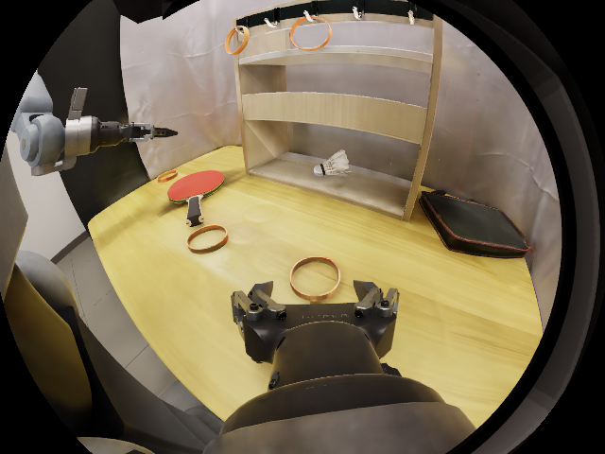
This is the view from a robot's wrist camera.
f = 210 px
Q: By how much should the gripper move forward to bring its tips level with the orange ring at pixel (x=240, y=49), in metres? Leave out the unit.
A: 0.077
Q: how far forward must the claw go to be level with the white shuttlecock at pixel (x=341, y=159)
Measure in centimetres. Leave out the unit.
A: 22.3
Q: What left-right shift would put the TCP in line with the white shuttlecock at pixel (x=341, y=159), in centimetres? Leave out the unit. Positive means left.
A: -7.3
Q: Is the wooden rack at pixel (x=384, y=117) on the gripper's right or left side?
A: right
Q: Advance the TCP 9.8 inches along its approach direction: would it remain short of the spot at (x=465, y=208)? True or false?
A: False.
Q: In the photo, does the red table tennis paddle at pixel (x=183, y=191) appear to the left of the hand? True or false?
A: True.
